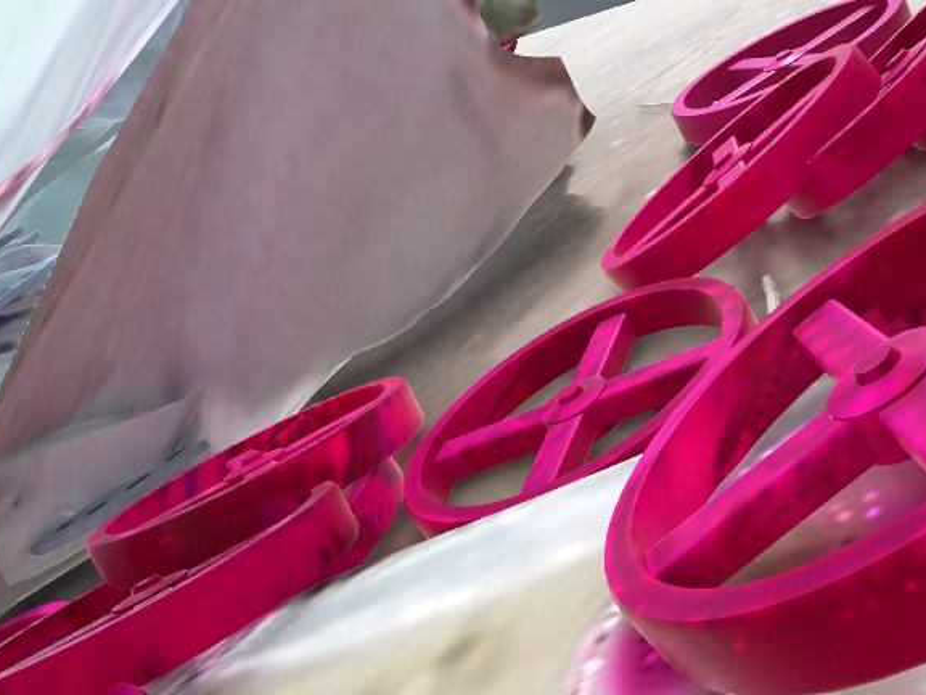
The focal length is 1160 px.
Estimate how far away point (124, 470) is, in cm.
25.9
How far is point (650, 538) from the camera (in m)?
0.116
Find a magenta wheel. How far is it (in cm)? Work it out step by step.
Pixel: (743, 163)
Opposite edges: (617, 288), (869, 61)
Apparent size = √((869 - 617)² + (288 - 61)²) = 339 px
Actual size ≈ 6.1 cm
Distance = focal length × actual size / apparent size = 1160 × 6.1 / 339 = 20.9 cm
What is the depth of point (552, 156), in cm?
29.5
